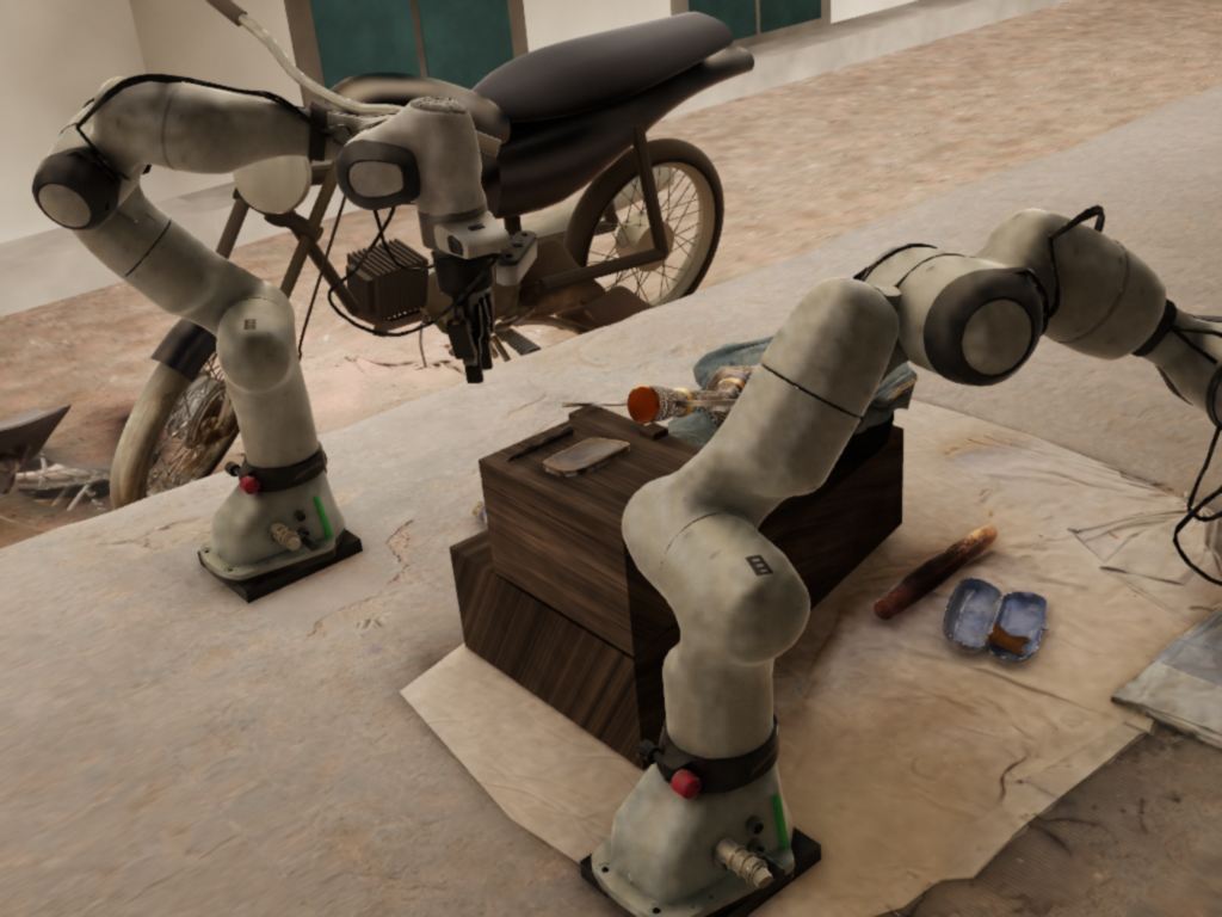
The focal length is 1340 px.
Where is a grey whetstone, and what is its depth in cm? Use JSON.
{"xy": [606, 451], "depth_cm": 160.6}
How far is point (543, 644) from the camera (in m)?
1.671
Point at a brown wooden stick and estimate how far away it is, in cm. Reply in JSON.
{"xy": [973, 545], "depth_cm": 191.8}
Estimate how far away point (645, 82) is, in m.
3.125
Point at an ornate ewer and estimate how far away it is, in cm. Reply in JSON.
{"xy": [727, 382], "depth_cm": 178.5}
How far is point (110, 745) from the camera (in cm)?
172.2
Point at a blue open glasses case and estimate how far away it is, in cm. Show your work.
Position in the image: (977, 623)
Edges: (946, 609), (1042, 634)
Span in the image = √((1042 − 946)² + (634 − 609)²) = 99 px
Actual span ≈ 12.5 cm
Depth = focal length × actual span / span in the image = 1340 × 12.5 / 99 = 169.2 cm
